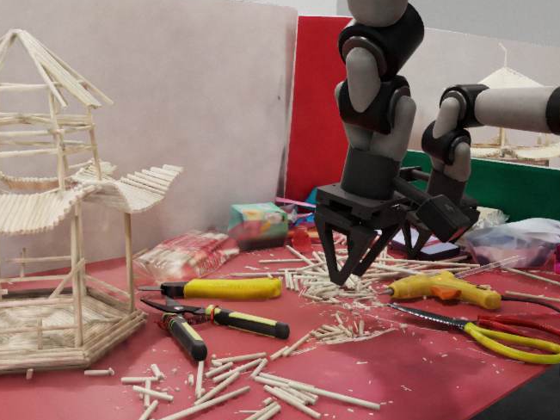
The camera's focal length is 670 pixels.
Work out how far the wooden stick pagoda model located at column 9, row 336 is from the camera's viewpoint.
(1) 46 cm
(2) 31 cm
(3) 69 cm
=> 3
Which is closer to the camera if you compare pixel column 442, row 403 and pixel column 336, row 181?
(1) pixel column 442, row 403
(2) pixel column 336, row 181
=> 1
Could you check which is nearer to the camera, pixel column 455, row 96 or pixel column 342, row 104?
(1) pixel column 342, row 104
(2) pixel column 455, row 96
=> 1
